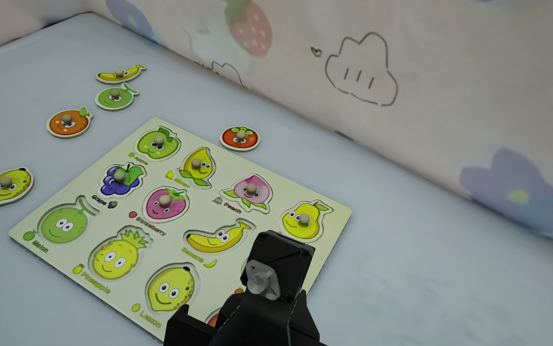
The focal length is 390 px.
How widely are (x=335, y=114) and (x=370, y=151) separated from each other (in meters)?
0.068

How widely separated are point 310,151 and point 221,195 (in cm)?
13.9

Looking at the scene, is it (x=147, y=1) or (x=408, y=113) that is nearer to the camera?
(x=408, y=113)

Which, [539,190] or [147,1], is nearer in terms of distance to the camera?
[539,190]

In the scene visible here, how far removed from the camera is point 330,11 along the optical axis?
1.278ft

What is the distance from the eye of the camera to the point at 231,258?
0.395 meters

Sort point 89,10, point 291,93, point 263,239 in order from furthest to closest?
point 89,10, point 291,93, point 263,239

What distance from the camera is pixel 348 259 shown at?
0.411m

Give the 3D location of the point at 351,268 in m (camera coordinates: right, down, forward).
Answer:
(0.078, 0.100, 0.403)

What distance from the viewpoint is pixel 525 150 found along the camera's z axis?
0.368 metres

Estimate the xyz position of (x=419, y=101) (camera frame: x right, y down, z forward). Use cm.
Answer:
(14.9, -7.4, 40.3)

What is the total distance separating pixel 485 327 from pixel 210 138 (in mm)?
379

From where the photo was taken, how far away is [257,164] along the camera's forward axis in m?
0.494

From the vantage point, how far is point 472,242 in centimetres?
43.4

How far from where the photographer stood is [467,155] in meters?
0.423

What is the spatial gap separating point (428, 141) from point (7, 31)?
67.6 centimetres

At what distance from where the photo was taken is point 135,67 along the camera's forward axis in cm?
61.1

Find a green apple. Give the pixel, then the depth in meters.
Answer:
[154,147], 0.492 meters

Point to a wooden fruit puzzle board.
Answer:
[146, 263]
